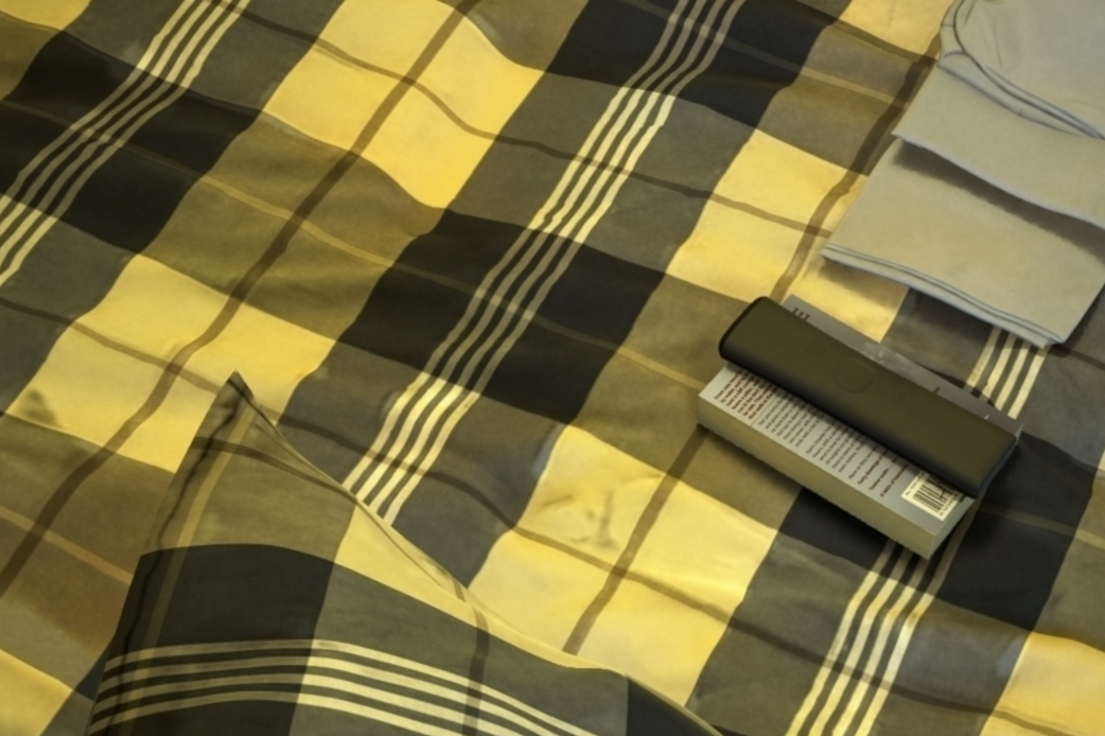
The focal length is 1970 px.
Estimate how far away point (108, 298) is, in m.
1.25
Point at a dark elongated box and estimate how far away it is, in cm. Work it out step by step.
Location: (957, 439)
Edge pixels: (734, 321), (998, 470)
Size in the image = √((998 - 734)² + (470 - 321)²) = 303 px
True size ≈ 18.8 cm
Depth = focal length · true size / size in the image = 1970 · 18.8 / 303 = 122.2 cm
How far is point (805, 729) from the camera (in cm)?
112.3
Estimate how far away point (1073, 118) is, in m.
1.35
